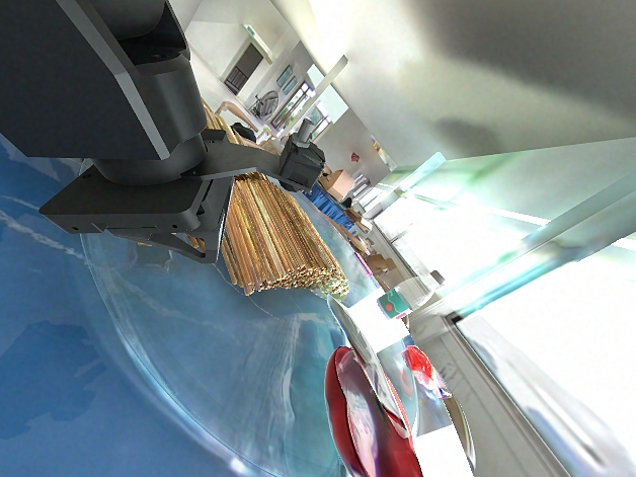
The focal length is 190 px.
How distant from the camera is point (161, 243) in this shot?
0.467 ft

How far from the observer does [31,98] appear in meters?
0.064

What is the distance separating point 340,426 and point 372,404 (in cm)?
14.9

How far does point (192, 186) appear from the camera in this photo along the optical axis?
0.347ft

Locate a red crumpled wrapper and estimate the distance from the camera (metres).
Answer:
[423,369], 0.596 metres

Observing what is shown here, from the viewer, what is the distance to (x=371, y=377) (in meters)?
0.266

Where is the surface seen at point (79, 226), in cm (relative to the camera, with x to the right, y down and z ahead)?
(-11.6, -0.6, 9.1)

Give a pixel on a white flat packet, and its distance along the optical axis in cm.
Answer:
(359, 341), 30.5 cm

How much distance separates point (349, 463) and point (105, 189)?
312 mm

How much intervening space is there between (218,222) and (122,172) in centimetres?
5.1

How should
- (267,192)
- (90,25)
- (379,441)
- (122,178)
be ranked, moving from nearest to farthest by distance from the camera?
(90,25), (122,178), (379,441), (267,192)

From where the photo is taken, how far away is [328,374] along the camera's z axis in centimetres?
26.0

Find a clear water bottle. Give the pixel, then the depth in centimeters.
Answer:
(404,300), 44.0 centimeters

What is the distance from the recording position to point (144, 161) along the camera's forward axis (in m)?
0.095

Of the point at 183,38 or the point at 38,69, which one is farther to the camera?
the point at 183,38

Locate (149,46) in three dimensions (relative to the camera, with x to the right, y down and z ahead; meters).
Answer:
(-0.090, -0.102, 0.099)

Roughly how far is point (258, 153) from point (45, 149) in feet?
0.300

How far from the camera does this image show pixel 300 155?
0.116 metres

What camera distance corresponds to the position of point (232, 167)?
11.6 centimetres

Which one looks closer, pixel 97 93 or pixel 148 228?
pixel 97 93
